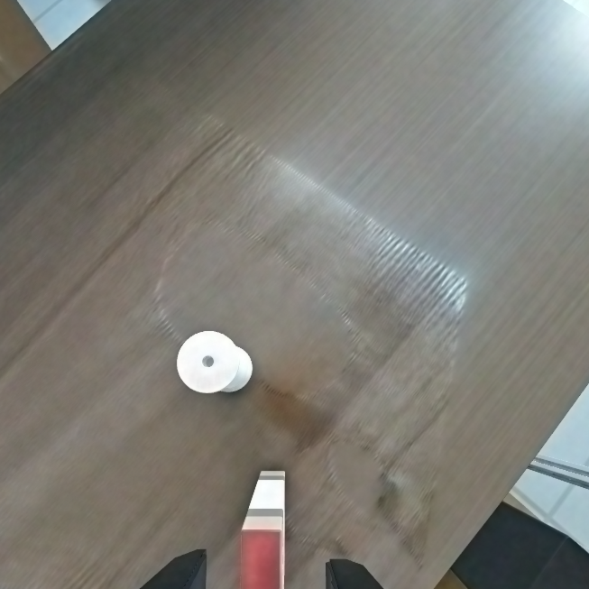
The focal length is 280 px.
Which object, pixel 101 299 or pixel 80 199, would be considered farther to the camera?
pixel 80 199

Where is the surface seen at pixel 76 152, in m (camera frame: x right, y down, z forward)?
(-0.161, -0.093, 0.228)

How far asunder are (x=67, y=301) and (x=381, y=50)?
297mm

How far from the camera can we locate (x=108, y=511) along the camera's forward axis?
0.141 metres

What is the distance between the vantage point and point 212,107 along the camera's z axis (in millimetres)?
244

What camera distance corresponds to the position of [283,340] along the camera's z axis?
0.598 feet

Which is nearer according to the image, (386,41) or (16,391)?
(16,391)

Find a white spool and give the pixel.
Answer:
(207, 353)

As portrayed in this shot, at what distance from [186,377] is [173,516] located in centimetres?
9.9

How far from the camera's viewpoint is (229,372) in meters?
0.127

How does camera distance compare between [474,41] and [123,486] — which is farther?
[474,41]

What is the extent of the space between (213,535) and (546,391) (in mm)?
228

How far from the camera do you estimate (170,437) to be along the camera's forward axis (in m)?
0.158

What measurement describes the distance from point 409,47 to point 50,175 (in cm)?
28.6

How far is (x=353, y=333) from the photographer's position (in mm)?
185

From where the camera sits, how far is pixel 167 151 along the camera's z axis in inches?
9.07

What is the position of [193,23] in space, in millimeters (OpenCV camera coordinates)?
(-81, -197, 271)

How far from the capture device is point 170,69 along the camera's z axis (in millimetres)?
255
